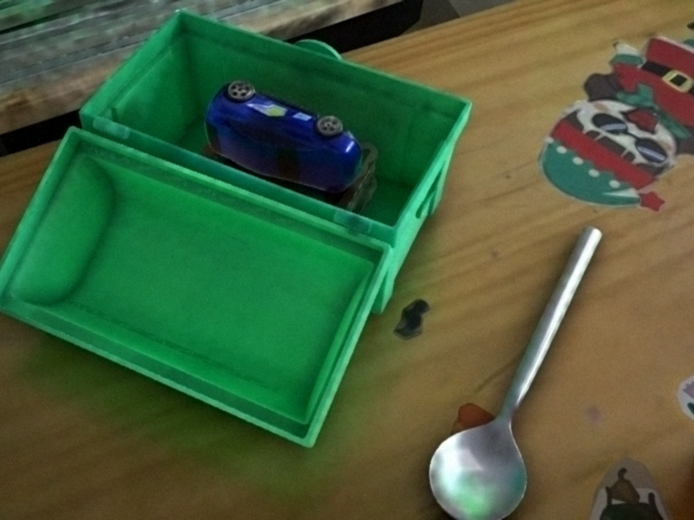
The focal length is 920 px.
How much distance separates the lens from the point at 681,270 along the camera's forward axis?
1.338 ft

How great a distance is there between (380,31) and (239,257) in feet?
2.242

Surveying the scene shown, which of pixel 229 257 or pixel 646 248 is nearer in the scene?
pixel 229 257

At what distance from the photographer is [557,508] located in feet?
1.105

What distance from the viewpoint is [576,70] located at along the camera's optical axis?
488 mm

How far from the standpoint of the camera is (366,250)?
342 mm

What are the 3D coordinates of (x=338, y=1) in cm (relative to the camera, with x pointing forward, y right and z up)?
(93.9, -0.9, 26.5)

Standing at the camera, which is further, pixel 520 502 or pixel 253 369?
pixel 253 369

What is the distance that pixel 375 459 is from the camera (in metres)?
0.346

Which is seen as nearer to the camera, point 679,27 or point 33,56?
point 679,27

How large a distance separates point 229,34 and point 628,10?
247 mm

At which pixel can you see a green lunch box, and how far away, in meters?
(242, 311), 0.372 meters

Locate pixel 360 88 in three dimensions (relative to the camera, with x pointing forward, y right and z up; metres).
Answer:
(0.393, 0.006, 0.073)

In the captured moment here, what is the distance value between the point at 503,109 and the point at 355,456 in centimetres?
20.8

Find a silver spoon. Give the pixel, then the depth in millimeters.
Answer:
[492, 463], 345 millimeters

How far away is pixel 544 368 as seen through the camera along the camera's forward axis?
0.373 meters

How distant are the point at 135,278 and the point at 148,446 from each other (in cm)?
7.4

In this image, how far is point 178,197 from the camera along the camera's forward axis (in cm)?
37.1

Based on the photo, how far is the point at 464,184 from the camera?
1.425ft
